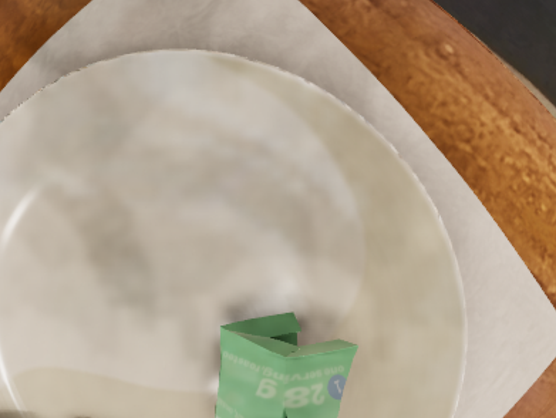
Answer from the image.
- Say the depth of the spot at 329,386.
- 0.113m
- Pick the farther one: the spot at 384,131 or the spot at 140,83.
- the spot at 384,131
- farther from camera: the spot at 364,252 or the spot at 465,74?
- the spot at 465,74
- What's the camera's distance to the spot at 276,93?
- 0.127m
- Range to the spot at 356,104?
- 0.155m
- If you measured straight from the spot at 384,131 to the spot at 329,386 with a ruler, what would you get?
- 0.101m
